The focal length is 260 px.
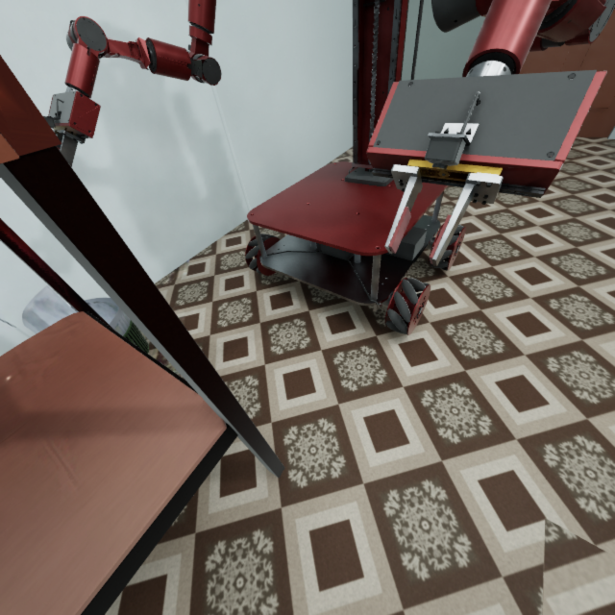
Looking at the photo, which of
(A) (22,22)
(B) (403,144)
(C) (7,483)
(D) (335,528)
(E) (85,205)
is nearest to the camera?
(E) (85,205)

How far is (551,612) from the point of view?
44.7 centimetres

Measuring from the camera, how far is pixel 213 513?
0.596 m

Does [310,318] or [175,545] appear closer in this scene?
[175,545]

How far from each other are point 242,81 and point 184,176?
2.016 feet

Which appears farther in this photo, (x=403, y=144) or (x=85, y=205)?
(x=403, y=144)

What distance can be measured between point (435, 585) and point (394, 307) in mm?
616

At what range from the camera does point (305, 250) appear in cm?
102.5

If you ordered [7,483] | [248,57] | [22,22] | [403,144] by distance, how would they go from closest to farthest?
[403,144], [7,483], [22,22], [248,57]

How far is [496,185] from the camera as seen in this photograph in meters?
0.215

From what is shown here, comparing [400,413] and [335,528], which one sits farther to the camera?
[400,413]

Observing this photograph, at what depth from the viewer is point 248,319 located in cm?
102.5

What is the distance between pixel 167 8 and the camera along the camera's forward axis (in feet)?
3.267

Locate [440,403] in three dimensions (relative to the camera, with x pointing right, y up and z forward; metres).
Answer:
(0.367, -0.263, 0.710)

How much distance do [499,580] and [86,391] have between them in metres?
0.842

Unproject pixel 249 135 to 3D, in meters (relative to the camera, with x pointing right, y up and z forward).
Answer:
(-0.334, 0.992, 1.483)

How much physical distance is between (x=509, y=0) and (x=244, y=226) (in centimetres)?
151.6

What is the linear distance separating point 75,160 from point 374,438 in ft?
4.377

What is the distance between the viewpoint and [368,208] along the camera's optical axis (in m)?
0.821

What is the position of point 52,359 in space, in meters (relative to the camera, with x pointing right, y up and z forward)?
(-0.542, -0.111, 0.548)

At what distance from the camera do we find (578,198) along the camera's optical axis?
137.2 centimetres

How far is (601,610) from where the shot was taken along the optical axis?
1.455 ft

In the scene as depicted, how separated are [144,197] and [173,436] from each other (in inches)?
44.15
